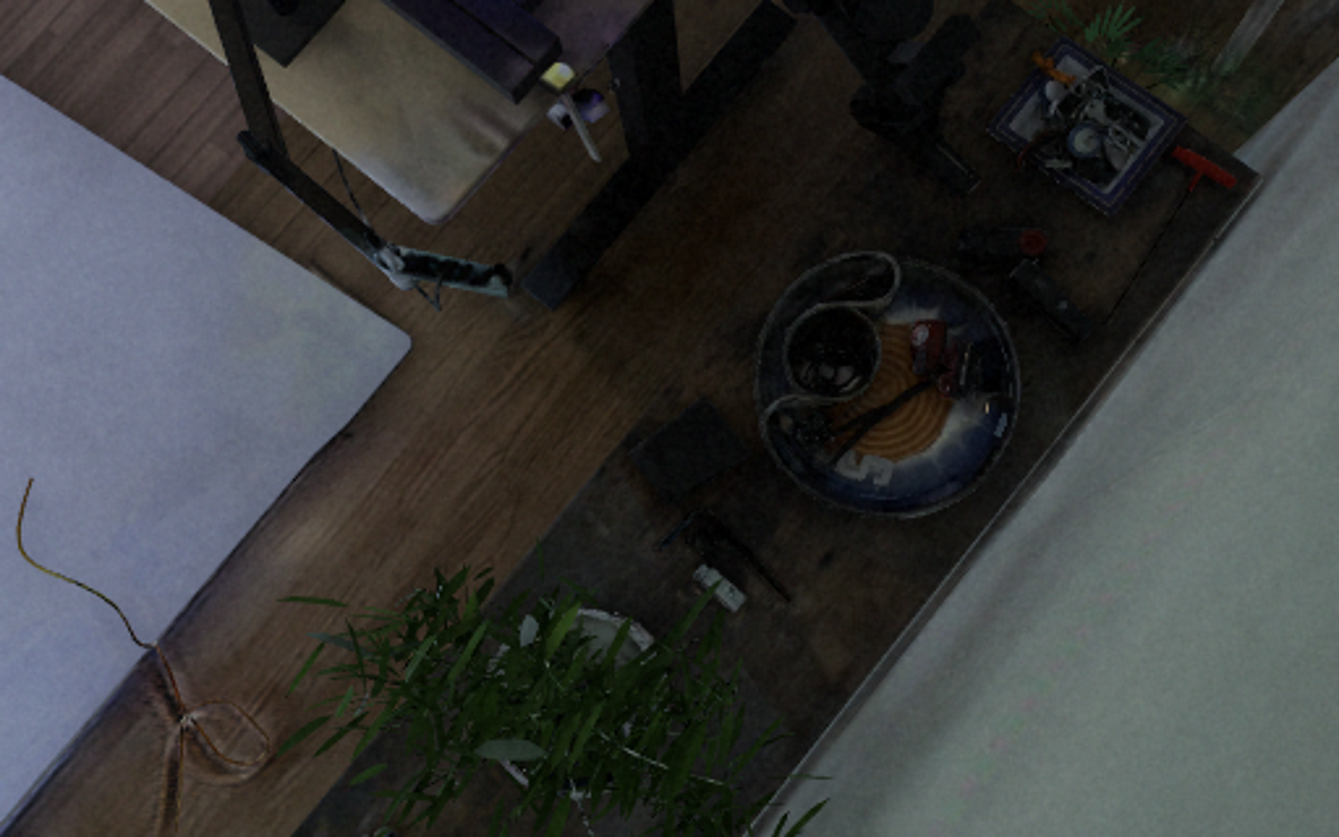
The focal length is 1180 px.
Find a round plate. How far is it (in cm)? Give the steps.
Location: (927, 472)
Endpoints: (753, 354), (1017, 420)
Apparent size = sqrt((1017 - 753)**2 + (420 - 354)**2) = 272 px
True size ~ 28.2 cm
Depth = focal length * true size / apparent size = 1180 * 28.2 / 272 = 122.3 cm
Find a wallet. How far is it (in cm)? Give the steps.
Location: (689, 438)
Endpoints: (651, 482), (728, 423)
Apparent size = sqrt((728 - 651)**2 + (482 - 423)**2) = 97 px
True size ~ 10.3 cm
Depth = focal length * true size / apparent size = 1180 * 10.3 / 97 = 125.3 cm
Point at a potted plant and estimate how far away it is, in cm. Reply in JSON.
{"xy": [566, 707], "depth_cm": 87.1}
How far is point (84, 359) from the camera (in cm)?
210.6
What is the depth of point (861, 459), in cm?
124.7
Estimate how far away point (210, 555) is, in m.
2.036
